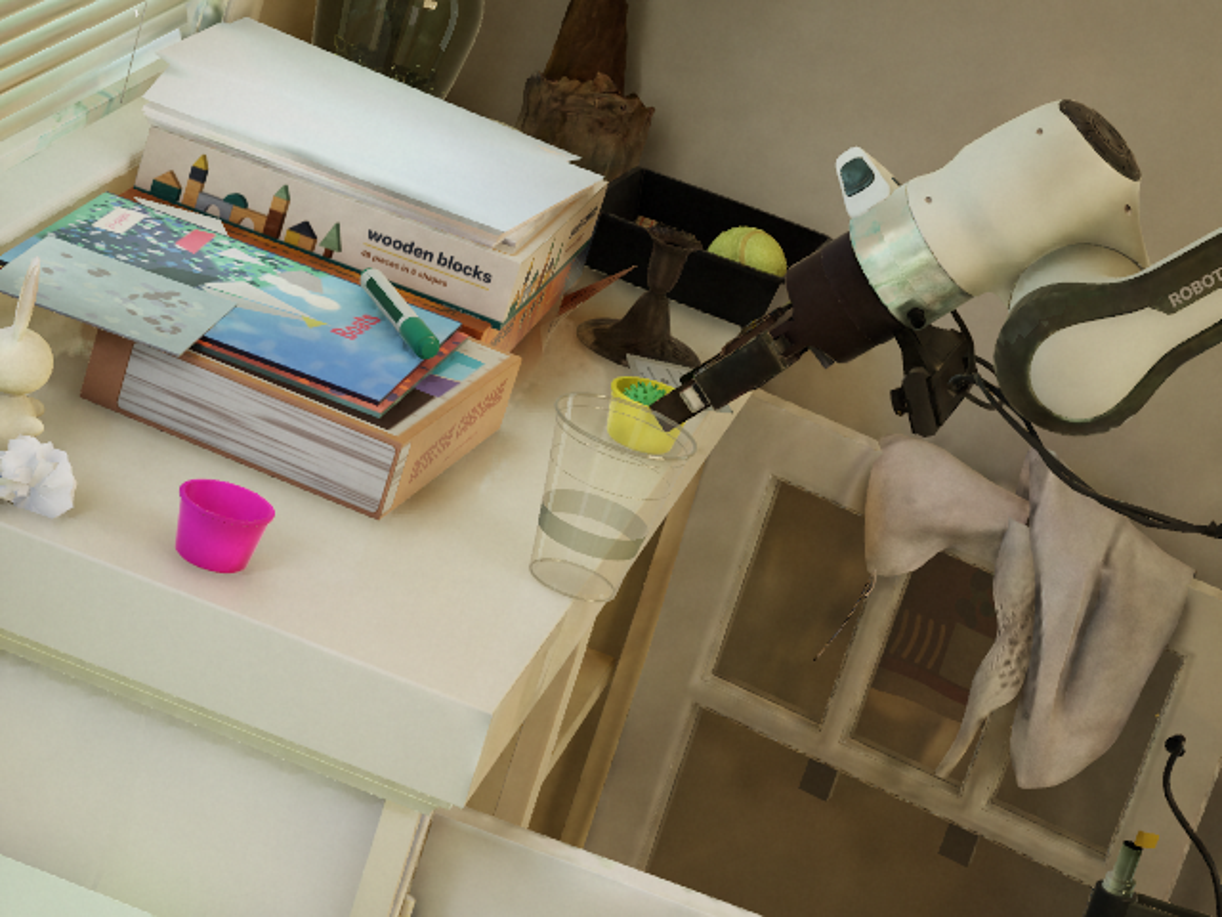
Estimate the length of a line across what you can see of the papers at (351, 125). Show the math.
Physical size ≈ 30.1 cm
Opposite edges: (158, 56), (567, 204)
Apparent size = √((567 - 158)² + (204 - 56)²) = 435 px
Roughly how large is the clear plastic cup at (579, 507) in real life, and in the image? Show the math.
Physical size ≈ 12.6 cm
Opposite edges: (538, 582), (637, 405)
Apparent size = √((637 - 538)² + (582 - 405)²) = 203 px
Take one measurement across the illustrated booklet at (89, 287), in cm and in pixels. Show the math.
Physical size ≈ 12.9 cm
Opposite edges: (12, 259), (208, 330)
Apparent size = √((208 - 12)² + (330 - 259)²) = 208 px
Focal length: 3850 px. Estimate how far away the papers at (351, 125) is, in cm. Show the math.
Depth = focal length · physical size / apparent size = 3850 · 30.1 / 435 = 266.4 cm
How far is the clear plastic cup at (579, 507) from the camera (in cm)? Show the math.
Depth = focal length · physical size / apparent size = 3850 · 12.6 / 203 = 239.0 cm
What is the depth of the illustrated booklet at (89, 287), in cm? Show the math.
Depth = focal length · physical size / apparent size = 3850 · 12.9 / 208 = 238.8 cm
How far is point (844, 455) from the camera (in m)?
3.130
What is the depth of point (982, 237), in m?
2.479
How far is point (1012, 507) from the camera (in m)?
3.080
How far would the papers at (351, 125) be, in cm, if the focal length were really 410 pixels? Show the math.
Depth = focal length · physical size / apparent size = 410 · 30.1 / 435 = 28.4 cm
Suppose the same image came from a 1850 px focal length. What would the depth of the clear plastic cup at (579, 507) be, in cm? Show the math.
Depth = focal length · physical size / apparent size = 1850 · 12.6 / 203 = 114.8 cm
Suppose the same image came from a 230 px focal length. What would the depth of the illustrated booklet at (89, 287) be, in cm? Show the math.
Depth = focal length · physical size / apparent size = 230 · 12.9 / 208 = 14.3 cm
